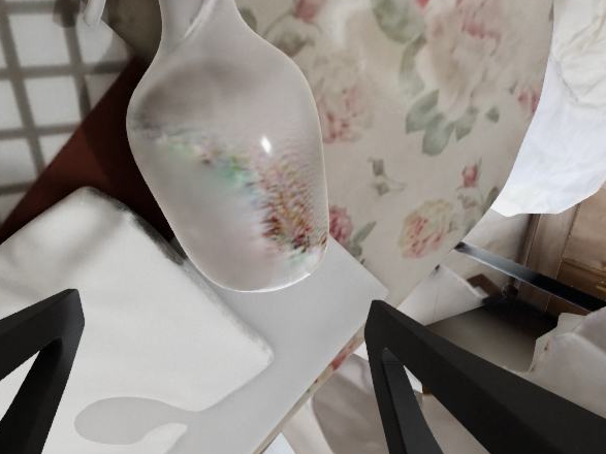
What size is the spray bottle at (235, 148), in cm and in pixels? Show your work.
Actual size ≈ 13.3 cm
Opposite edges: (161, 13), (306, 276)
Size in the image = √((306 − 161)² + (276 − 13)²) = 300 px
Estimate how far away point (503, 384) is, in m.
0.07
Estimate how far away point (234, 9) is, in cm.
16.1
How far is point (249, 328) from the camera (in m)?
0.28
